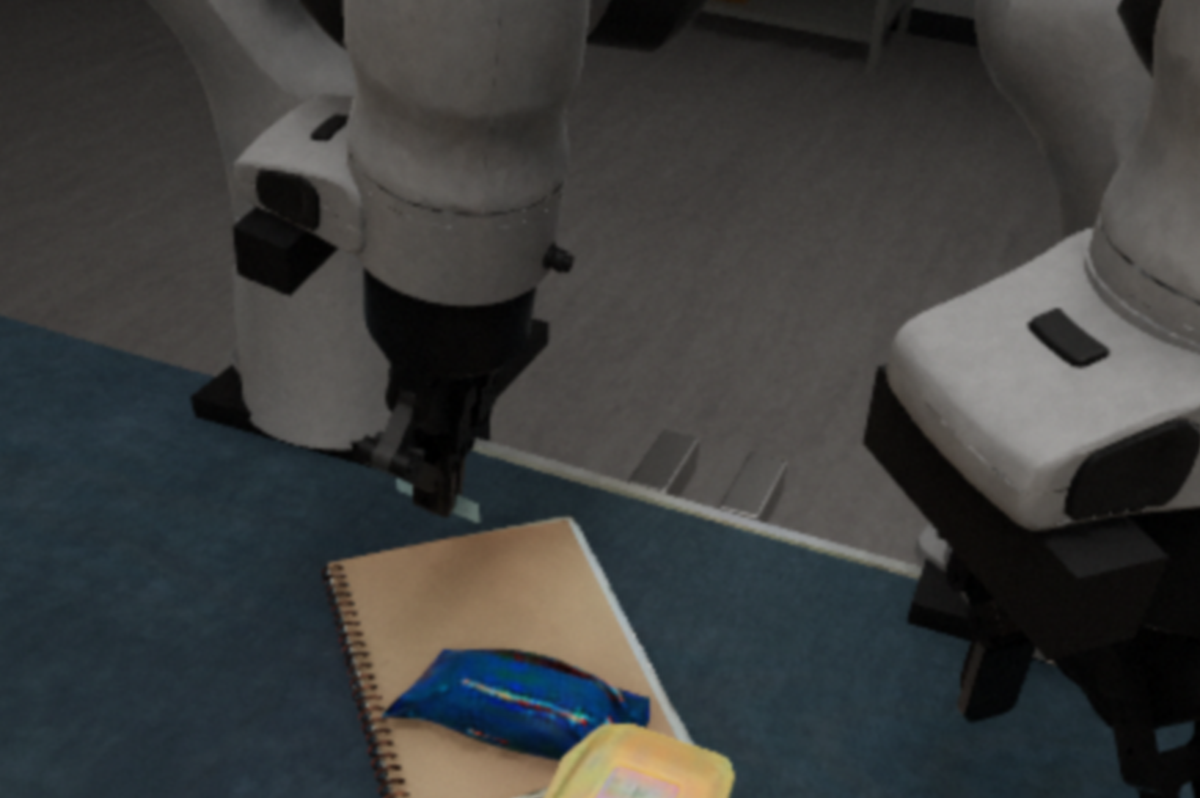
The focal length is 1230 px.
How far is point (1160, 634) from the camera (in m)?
0.344
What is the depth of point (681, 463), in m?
0.907
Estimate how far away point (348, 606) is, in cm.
69.9
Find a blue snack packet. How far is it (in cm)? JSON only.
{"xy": [524, 714], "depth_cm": 61.4}
